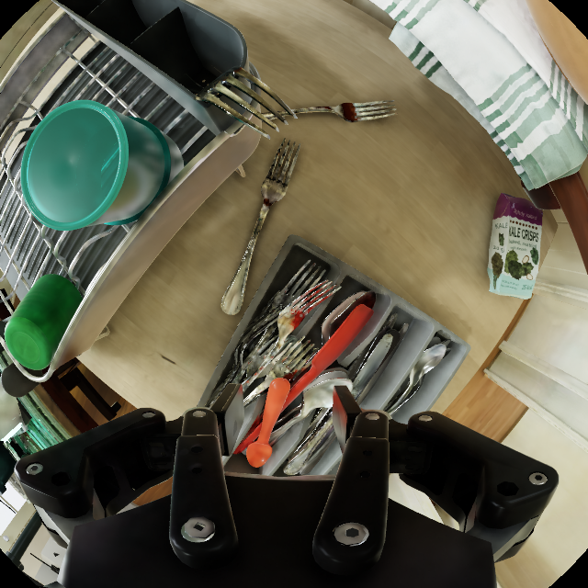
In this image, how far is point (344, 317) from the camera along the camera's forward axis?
29.0cm

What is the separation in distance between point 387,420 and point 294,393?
21.7 centimetres

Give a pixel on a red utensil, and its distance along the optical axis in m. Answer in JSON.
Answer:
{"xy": [344, 334], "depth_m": 0.260}

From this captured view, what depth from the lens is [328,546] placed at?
0.093 feet

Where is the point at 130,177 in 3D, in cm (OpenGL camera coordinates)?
(-7.9, 5.6, -10.5)

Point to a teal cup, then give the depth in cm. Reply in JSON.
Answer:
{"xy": [90, 156], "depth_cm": 8.6}

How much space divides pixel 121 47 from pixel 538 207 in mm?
438

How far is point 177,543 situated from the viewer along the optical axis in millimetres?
27

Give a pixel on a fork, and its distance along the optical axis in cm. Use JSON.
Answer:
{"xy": [206, 92], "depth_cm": 9.9}

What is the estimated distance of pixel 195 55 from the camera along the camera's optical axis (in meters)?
0.162

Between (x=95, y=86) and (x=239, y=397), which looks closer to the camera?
(x=239, y=397)

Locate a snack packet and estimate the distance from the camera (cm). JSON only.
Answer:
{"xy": [511, 220], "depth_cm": 25.0}

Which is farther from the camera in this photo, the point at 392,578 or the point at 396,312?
the point at 396,312

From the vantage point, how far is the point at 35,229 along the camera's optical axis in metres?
0.228

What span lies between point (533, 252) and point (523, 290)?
56 mm

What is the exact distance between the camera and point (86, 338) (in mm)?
205

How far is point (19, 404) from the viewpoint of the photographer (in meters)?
0.331

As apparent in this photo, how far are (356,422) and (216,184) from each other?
20.4 cm

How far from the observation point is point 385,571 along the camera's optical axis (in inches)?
0.99

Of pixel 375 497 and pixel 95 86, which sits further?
pixel 95 86

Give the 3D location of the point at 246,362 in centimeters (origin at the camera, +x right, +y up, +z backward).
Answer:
(-5.2, -7.5, -28.4)
